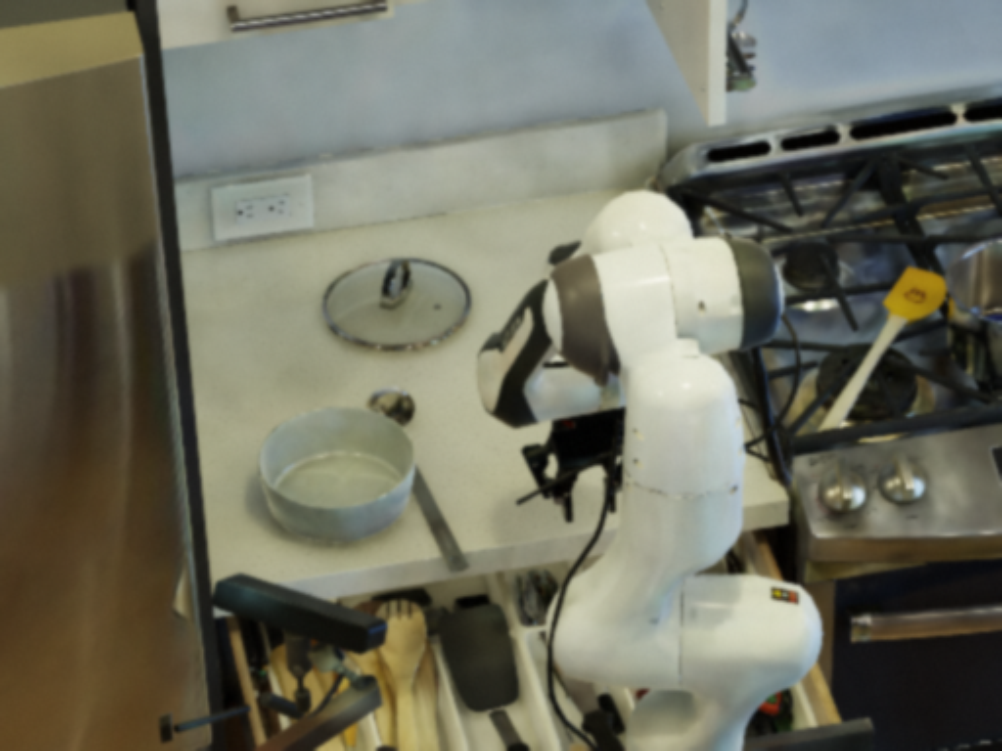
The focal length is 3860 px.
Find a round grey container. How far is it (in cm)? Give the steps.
Position in the image: (335, 499)
Edge pixels: (260, 475), (414, 475)
Size in the image = 414 − 260 = 154 px
Physical size ≈ 17.9 cm
Distance from the camera = focal length × physical size / size in the image = 3860 × 17.9 / 154 = 448.7 cm
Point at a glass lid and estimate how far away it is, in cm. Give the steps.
Position in the image: (390, 321)
Edge pixels: (320, 305), (471, 305)
Size in the image = 471 − 320 = 151 px
Physical size ≈ 18.1 cm
Distance from the camera = focal length × physical size / size in the image = 3860 × 18.1 / 151 = 462.7 cm
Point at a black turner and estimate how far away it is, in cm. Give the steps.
Position in the image: (474, 642)
Edge pixels: (467, 608), (499, 737)
Size in the image = √((499 − 467)² + (737 − 608)²) = 133 px
Physical size ≈ 15.6 cm
Distance from the camera = focal length × physical size / size in the image = 3860 × 15.6 / 133 = 452.8 cm
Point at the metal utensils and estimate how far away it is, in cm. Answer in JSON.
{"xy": [527, 597], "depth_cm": 440.9}
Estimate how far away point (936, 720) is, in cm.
455.8
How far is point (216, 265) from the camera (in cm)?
471.5
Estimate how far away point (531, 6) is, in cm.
464.6
